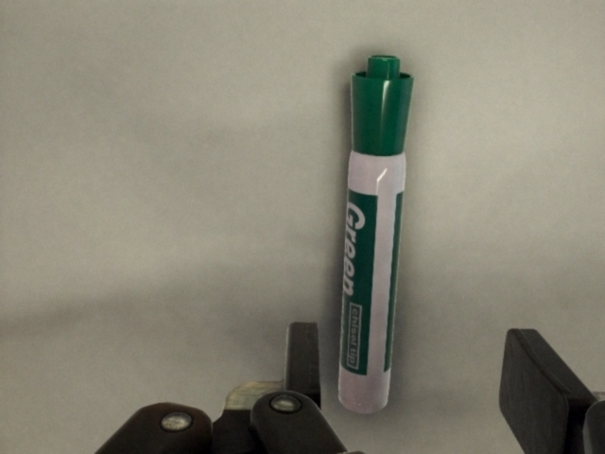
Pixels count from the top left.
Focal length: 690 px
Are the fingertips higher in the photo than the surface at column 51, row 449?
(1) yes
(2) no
1

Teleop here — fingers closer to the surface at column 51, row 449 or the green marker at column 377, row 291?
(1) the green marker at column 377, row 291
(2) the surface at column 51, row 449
1

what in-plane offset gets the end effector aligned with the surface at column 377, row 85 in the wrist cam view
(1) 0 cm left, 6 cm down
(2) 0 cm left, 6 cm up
2

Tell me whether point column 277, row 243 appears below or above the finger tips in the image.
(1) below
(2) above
2

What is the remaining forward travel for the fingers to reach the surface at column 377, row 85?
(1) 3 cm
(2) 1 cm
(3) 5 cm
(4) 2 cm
3

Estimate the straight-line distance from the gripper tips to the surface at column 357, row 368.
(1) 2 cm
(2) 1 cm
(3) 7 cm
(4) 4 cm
3

